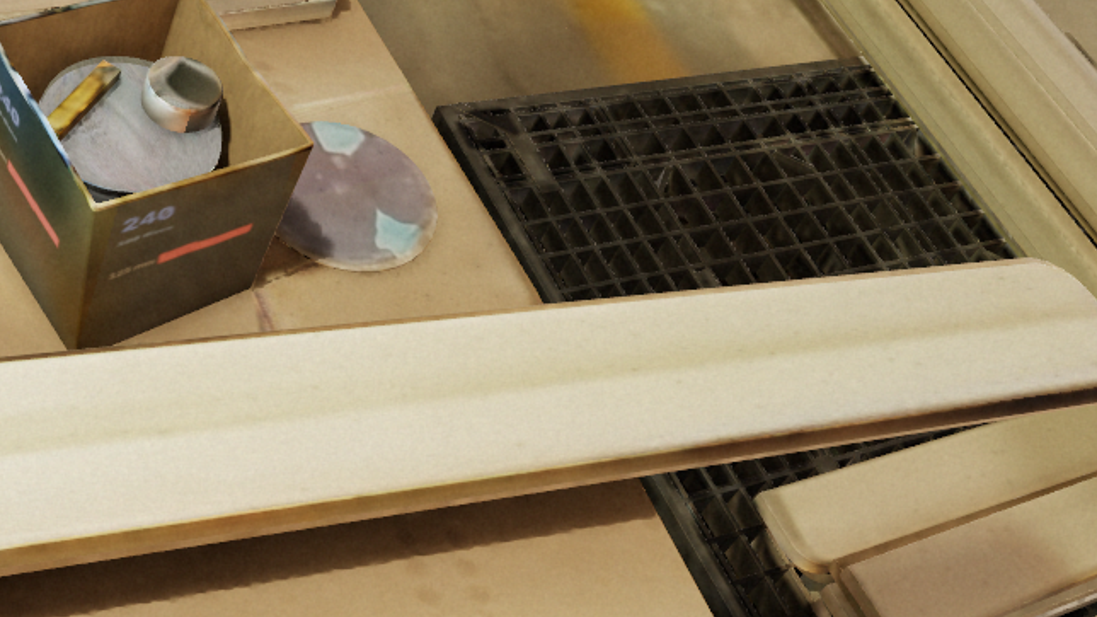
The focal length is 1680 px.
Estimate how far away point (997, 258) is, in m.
2.22
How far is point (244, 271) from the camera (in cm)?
94.7
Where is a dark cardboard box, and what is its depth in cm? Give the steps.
Pixel: (80, 265)
Opposite edges: (43, 12), (223, 299)
Apparent span = sqrt((223 - 43)**2 + (299 - 12)**2) = 339 px
Physical span ~ 18.6 cm
Distance from the camera = focal length * physical span / apparent span = 1680 * 18.6 / 339 = 92.2 cm
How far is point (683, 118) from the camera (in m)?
2.21
